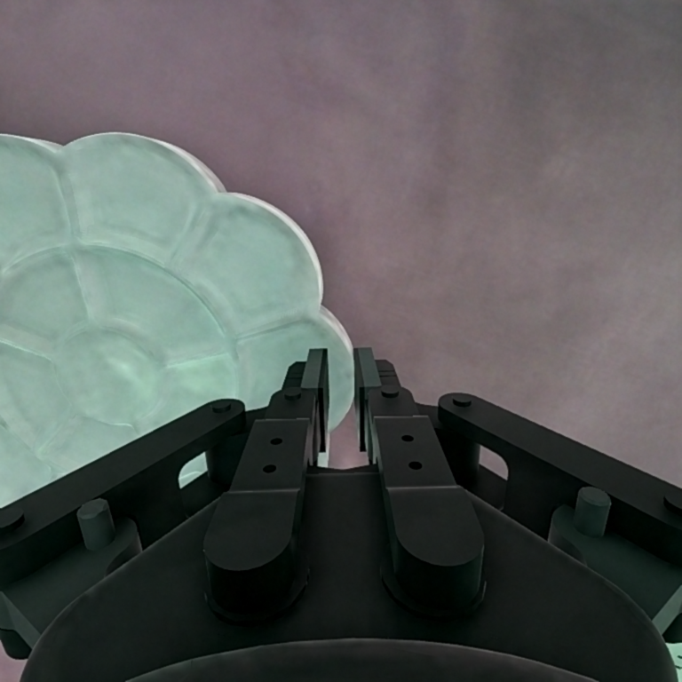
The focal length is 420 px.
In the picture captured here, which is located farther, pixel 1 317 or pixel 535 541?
pixel 1 317

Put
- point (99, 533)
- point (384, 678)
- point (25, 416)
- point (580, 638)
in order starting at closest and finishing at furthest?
point (384, 678)
point (580, 638)
point (99, 533)
point (25, 416)

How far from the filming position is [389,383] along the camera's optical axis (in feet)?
0.436

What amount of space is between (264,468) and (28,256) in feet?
0.395

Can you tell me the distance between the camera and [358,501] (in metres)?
0.076

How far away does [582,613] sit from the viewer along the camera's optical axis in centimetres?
5.5

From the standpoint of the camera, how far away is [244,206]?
13.4 centimetres

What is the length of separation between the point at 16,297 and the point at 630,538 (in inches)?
7.46

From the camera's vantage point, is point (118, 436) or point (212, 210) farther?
point (118, 436)

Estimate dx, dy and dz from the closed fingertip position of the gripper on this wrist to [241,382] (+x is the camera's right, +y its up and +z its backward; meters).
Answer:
(-0.037, -0.001, -0.001)

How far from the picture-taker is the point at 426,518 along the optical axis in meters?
0.060

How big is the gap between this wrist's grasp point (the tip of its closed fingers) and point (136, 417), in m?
0.079

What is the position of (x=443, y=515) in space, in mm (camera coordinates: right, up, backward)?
(15, -25, -60)

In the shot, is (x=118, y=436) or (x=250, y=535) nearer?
(x=250, y=535)

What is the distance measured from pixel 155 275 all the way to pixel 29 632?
10.8 cm

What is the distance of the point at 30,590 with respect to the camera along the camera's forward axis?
2.66 inches

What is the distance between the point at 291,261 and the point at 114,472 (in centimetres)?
8.5

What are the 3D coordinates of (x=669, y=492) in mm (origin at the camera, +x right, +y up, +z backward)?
(57, -26, -73)

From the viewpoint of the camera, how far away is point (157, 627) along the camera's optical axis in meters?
0.055

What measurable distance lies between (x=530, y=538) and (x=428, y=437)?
0.025 m

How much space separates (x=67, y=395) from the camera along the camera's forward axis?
155 mm

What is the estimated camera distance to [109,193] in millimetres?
140

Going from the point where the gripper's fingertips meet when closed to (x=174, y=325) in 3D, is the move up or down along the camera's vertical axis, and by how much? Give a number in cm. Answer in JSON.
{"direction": "up", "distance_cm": 2.0}

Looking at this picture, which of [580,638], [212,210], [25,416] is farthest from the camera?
[25,416]

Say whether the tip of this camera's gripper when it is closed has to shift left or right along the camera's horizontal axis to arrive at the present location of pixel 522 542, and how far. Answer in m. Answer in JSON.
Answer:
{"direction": "right", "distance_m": 0.029}

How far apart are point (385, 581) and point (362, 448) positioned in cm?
6.9

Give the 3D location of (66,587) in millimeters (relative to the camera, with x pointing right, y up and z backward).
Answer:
(-45, -40, -68)
